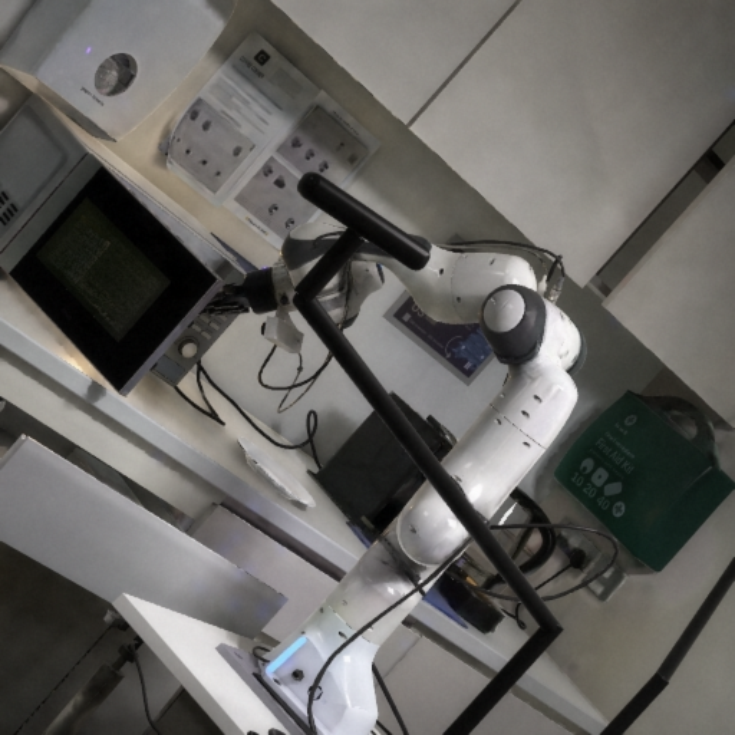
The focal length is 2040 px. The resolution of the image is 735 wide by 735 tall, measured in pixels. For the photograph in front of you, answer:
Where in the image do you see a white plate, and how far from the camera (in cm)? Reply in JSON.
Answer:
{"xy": [279, 475], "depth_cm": 374.8}

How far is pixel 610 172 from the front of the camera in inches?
154.26

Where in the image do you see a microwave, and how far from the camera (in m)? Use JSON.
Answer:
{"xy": [55, 233], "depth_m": 3.329}

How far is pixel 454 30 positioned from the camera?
3.580 metres

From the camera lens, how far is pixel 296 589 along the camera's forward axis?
12.005 ft

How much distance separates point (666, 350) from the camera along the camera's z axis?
4.161 m

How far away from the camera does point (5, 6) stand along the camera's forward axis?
3477mm

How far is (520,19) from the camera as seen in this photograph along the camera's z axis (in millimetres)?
3627

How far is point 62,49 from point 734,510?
1.805 m

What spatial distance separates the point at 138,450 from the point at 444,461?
0.592m

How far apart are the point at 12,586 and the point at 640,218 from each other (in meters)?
1.460

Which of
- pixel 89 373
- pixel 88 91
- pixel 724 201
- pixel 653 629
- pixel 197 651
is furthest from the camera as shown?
pixel 653 629

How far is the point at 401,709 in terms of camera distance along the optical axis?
3.950 m

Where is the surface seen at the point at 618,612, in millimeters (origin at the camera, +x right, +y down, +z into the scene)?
(543, 531, 4418)

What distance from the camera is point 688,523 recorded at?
4.353 meters

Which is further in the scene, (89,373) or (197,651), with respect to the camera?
(89,373)

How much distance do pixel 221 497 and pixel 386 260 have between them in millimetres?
572

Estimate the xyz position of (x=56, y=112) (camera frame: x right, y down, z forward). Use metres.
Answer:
(-0.534, -0.438, 3.504)
